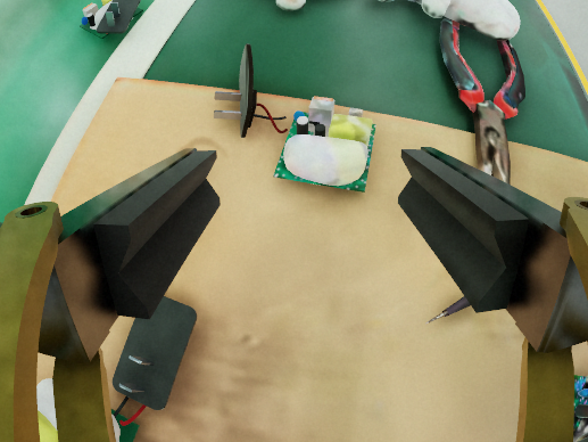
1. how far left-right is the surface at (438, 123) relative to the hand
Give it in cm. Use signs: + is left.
-8.4
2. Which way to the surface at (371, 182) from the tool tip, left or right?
right
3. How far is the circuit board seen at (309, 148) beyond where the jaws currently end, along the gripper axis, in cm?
3.6
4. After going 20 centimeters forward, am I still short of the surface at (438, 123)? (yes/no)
no
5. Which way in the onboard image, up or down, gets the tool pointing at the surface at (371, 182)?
down
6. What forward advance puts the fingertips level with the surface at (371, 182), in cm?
5.1
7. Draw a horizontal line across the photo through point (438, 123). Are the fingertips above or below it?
below
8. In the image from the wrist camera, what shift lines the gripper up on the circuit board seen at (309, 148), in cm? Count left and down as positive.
-0.1, -0.2
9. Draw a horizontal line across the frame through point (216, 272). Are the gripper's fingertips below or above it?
above
